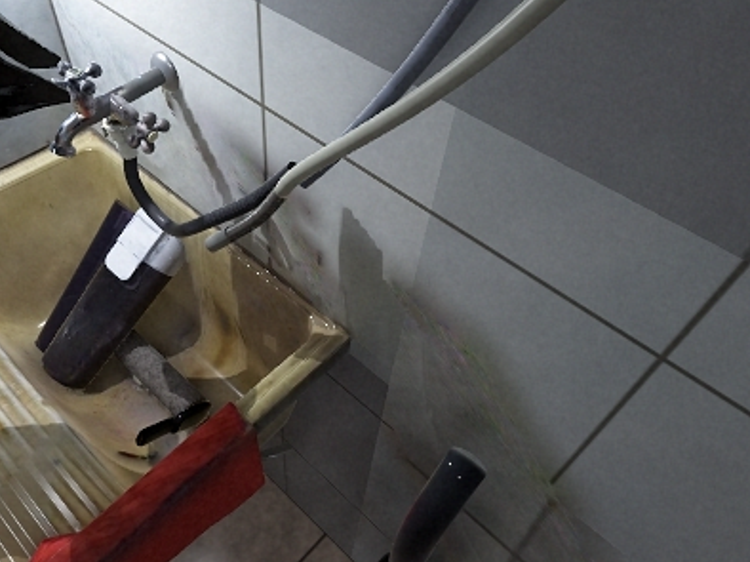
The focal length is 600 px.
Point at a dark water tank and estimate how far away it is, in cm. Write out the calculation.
Position in the image: (75, 355)
Opposite edges: (53, 379), (144, 262)
Apparent size = sqrt((144 - 53)^2 + (379 - 262)^2) = 148 px
True size ≈ 24.5 cm
Depth = focal length * true size / apparent size = 600 * 24.5 / 148 = 99.3 cm
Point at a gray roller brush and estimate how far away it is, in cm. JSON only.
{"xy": [176, 395], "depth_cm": 96.2}
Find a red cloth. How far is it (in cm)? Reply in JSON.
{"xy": [130, 534], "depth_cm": 60.7}
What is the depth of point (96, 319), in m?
0.962
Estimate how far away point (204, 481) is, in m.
0.661
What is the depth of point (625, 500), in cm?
56.8
